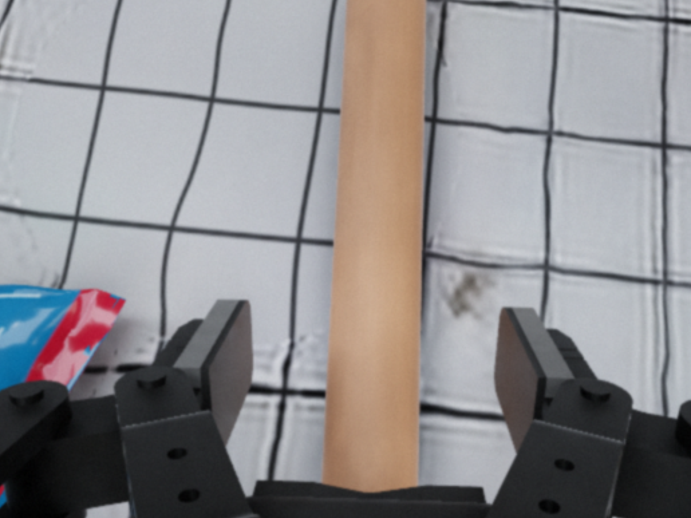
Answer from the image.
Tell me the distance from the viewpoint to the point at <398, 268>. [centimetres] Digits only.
18.4
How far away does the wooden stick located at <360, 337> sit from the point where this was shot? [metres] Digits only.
0.178
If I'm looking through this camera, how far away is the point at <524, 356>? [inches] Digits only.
5.0
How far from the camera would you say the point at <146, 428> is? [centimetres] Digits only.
9.0
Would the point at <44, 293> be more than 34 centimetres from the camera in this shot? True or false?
False
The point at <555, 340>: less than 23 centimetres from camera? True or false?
True
